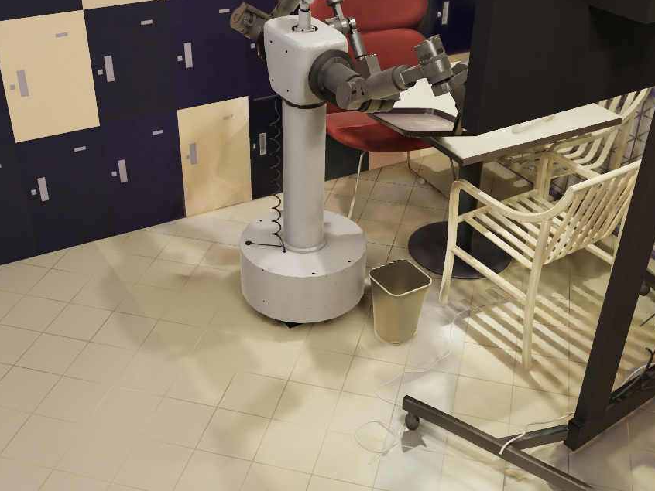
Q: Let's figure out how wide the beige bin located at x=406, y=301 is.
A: 0.20 m.
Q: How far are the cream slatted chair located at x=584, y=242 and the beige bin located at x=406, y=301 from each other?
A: 0.70 m.
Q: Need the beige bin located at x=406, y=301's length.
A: 0.33 m.
